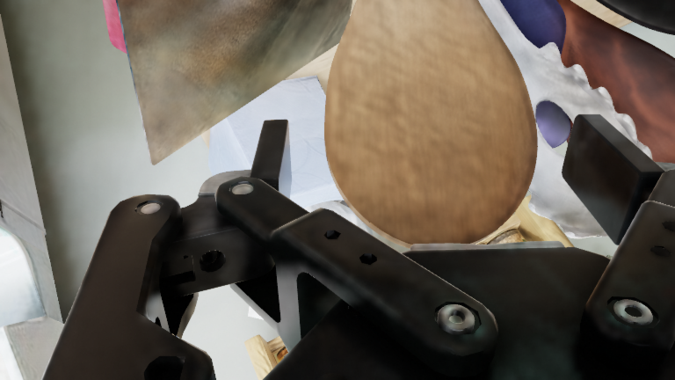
Checking alignment with the surface at 318,174: does the arm go left or right?
left
Tell me how to nudge the arm so it's aiming right at the surface at 234,71. (Unit: mm)
left by 63 millimeters / up by 12 millimeters
In which direction and by how much should the end effector translate sideways to align with the surface at 591,84, in mm?
right by 99 millimeters
Please report the up or down distance, in the wrist camera image, between the gripper's pointing line and the surface at 318,174. (Unit: mm)
down by 156 millimeters
What's the camera depth reading for the surface at 234,71, in mm?
roughly 181 millimeters
